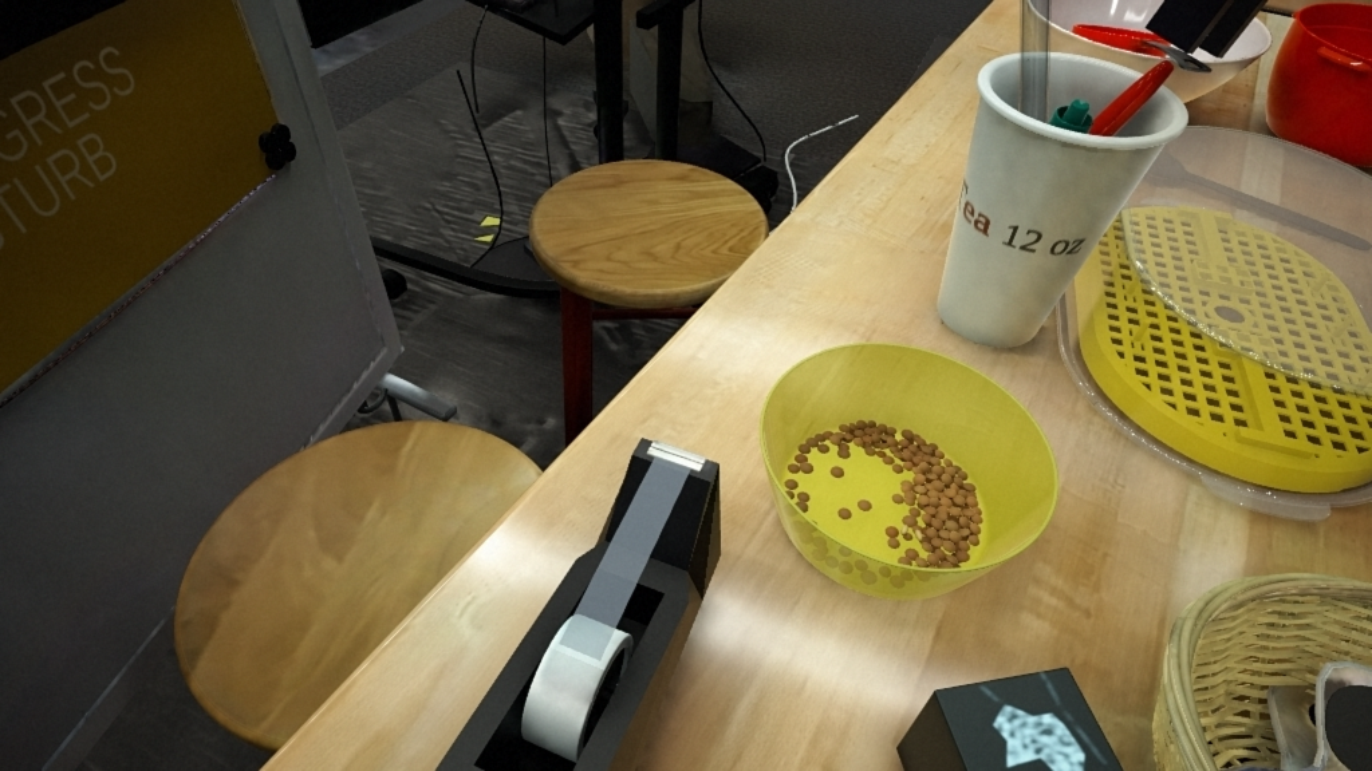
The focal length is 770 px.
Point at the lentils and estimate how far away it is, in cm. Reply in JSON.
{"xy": [958, 526], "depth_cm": 33.6}
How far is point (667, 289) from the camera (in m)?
0.942
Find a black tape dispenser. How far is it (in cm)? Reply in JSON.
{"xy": [594, 663], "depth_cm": 23.0}
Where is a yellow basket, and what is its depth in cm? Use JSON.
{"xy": [1207, 625], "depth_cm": 25.3}
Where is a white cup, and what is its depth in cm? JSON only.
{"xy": [1055, 180], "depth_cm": 33.9}
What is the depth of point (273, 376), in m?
1.116
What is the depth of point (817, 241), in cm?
49.0
